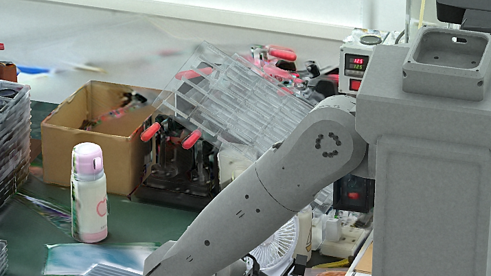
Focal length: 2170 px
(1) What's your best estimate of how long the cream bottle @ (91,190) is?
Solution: Approx. 0.7 feet.
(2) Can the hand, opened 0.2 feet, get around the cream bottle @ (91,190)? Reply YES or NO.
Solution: NO.
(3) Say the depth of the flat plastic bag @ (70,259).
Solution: Approx. 15.1 feet.
